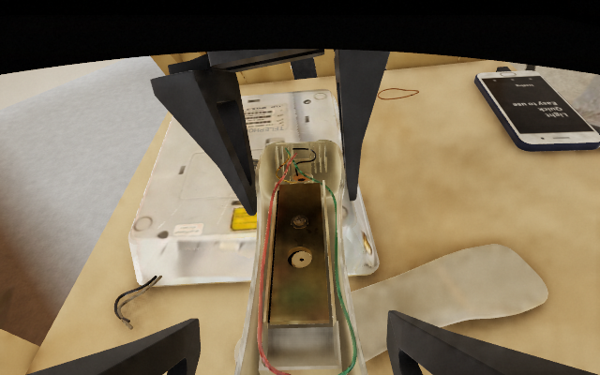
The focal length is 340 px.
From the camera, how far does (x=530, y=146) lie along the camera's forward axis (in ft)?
1.032

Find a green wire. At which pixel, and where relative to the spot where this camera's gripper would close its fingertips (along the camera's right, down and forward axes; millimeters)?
(347, 371), offset (18, 8, -13)

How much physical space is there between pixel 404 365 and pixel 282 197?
3.62 inches

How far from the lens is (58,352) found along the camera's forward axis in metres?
0.217

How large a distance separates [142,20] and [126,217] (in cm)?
31.1

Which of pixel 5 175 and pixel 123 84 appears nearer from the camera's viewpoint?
pixel 5 175

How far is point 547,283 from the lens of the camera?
0.737 ft

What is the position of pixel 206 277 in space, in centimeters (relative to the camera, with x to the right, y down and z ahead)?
(-6.6, 6.3, 23.8)

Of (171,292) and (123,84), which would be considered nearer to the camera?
(171,292)

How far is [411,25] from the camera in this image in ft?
0.073

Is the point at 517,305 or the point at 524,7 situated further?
the point at 517,305

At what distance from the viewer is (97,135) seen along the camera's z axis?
116.7 centimetres

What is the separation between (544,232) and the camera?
0.832 feet

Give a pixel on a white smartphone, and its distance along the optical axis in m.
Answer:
(527, 101), 0.362 m

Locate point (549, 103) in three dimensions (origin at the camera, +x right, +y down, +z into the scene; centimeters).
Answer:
(26.4, -8.9, 35.6)

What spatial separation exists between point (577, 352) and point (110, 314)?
0.293m

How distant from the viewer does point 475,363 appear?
0.065m

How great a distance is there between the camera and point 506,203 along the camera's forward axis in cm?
27.6

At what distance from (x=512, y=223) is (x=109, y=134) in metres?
1.241
